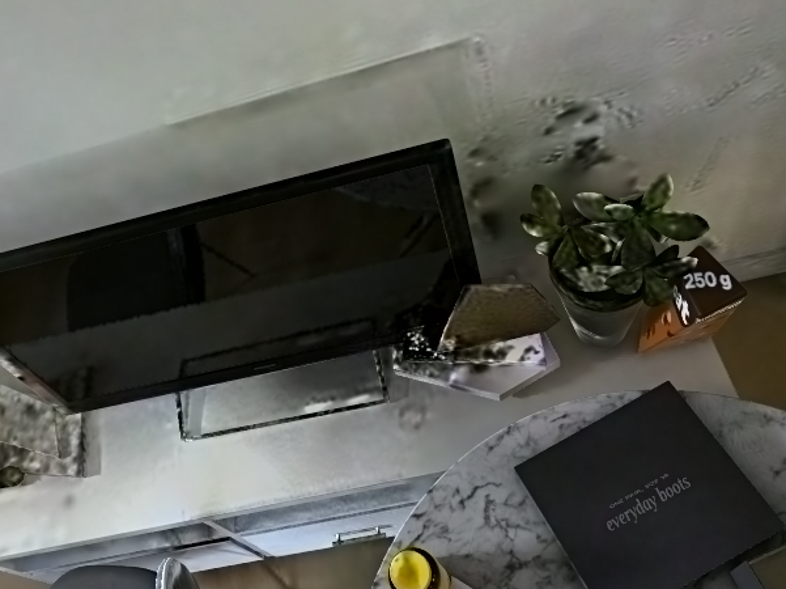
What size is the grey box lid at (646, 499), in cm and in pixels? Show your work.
Physical size ≈ 30.7 cm
Edge pixels: (561, 548), (727, 453)
Apparent size = √((727 - 561)² + (548 - 453)²) = 191 px
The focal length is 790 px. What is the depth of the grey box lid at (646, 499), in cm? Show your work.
Distance from the camera = focal length × physical size / apparent size = 790 × 30.7 / 191 = 127.0 cm
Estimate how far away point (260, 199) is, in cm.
128.0
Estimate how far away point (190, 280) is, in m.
1.442
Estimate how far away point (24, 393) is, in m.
1.893
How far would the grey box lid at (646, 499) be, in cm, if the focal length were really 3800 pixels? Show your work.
Distance from the camera = focal length × physical size / apparent size = 3800 × 30.7 / 191 = 610.8 cm
